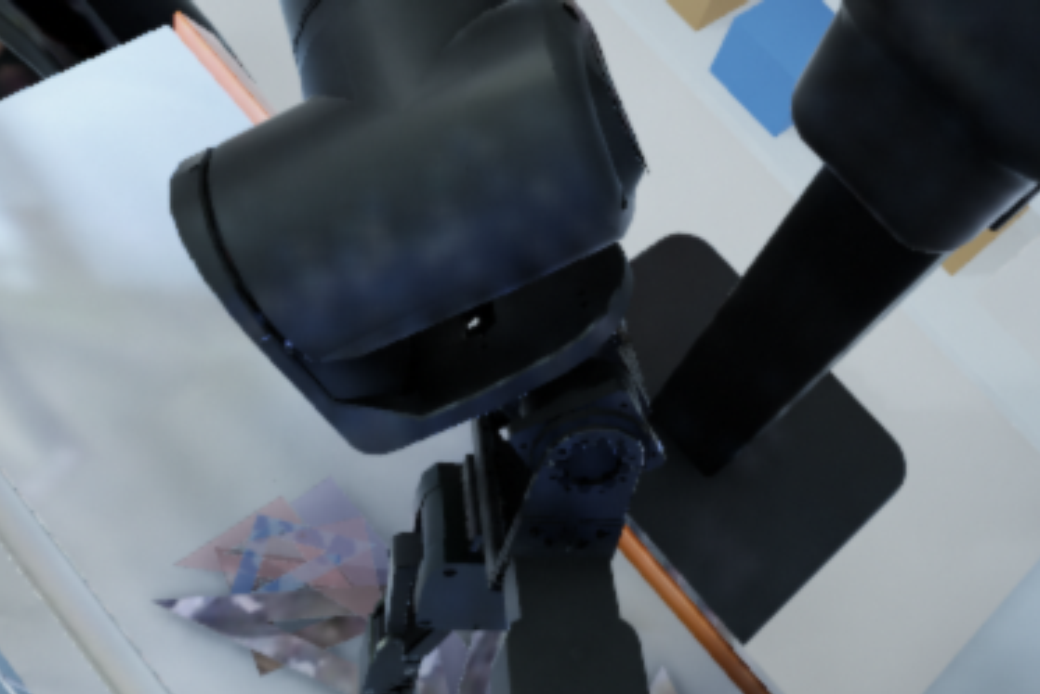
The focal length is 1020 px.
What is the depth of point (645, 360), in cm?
162.5
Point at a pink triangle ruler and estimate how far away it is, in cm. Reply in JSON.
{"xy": [313, 561], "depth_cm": 57.7}
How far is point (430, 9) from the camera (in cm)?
28.6
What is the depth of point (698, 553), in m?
1.52
